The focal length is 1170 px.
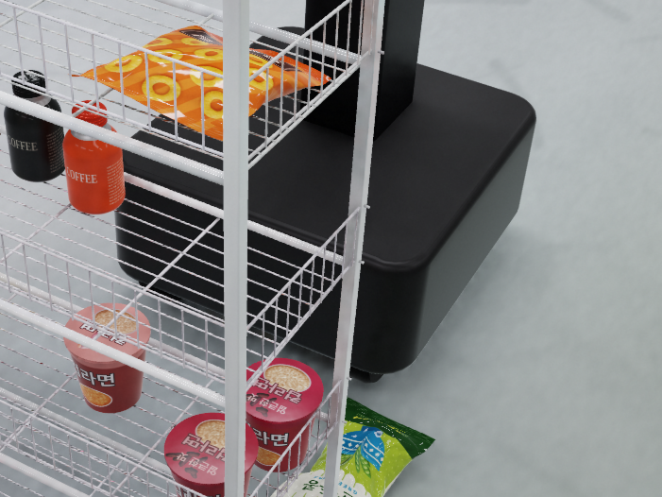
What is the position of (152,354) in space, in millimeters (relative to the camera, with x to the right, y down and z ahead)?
(-307, 183, 2038)

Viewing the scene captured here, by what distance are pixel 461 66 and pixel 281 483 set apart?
141.7 cm

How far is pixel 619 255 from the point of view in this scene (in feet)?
7.68

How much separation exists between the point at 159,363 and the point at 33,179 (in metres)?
0.68

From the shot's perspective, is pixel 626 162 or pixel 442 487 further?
pixel 626 162

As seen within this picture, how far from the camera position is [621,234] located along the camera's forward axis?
239.9 cm

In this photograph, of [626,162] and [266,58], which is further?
[626,162]

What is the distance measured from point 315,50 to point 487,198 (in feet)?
2.93

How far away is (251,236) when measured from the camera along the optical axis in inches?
73.40

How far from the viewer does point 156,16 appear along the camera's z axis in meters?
3.01

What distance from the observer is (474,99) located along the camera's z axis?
2.18 metres

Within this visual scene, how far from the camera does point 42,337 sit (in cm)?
205.5

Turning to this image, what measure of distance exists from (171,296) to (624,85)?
138.2cm

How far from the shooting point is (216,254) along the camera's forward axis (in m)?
1.93

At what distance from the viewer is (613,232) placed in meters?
2.40

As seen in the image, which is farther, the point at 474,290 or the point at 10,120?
the point at 474,290

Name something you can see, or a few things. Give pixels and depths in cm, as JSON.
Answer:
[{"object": "white wire rack", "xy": [232, 212], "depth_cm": 98.7}]

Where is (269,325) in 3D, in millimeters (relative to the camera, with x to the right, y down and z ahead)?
(-102, 128, 1957)
